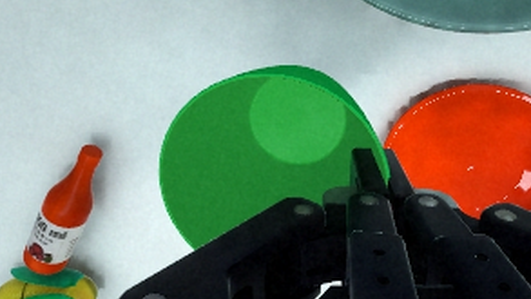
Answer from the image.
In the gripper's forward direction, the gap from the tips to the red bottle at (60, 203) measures 10.5 cm.
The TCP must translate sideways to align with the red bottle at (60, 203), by 18.2 cm to the left.
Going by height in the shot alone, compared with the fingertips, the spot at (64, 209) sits lower.
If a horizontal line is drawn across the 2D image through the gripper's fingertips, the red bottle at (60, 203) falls below it.
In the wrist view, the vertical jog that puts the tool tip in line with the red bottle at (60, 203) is 8.0 cm down.
